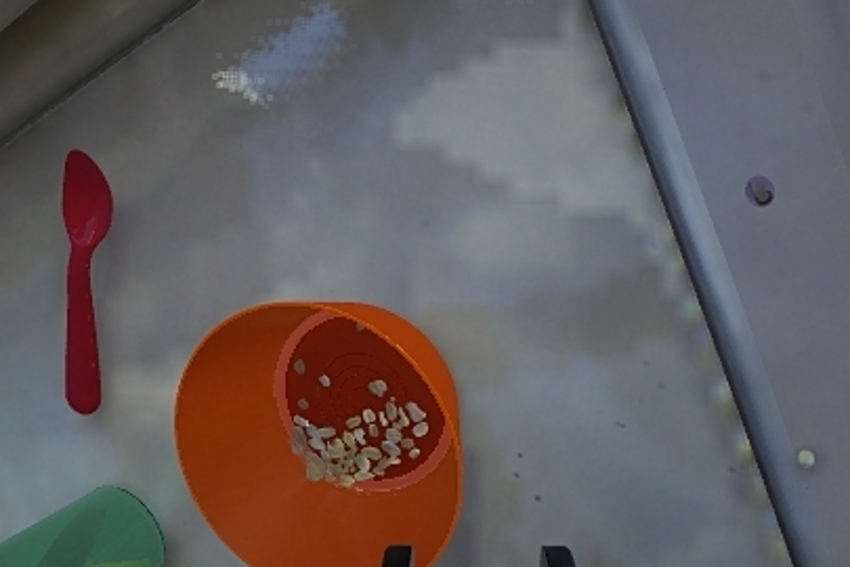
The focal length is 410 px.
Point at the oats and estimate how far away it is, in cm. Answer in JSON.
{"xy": [370, 452], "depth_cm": 19.7}
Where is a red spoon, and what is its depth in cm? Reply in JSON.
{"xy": [80, 177], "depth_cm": 21.8}
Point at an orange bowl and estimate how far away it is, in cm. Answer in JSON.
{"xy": [255, 355], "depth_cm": 18.9}
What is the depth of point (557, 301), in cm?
17.3
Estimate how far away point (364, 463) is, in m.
0.198
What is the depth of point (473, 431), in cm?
18.9
